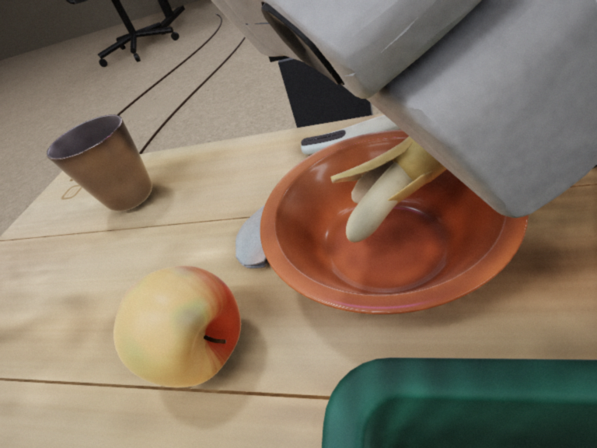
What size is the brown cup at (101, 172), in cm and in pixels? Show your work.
Actual size ~ 9.9 cm
Opposite edges: (78, 125), (121, 211)
Size in the image = sqrt((121 - 78)**2 + (211 - 125)**2) = 96 px
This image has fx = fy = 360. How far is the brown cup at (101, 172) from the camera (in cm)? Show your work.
Distance = focal length * actual size / size in the image = 360 * 9.9 / 96 = 37.1 cm
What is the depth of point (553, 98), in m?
0.093
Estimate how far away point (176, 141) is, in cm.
151.4
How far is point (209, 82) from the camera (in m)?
1.915
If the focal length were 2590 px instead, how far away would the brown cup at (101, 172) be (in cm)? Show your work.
Distance = focal length * actual size / size in the image = 2590 * 9.9 / 96 = 267.1 cm
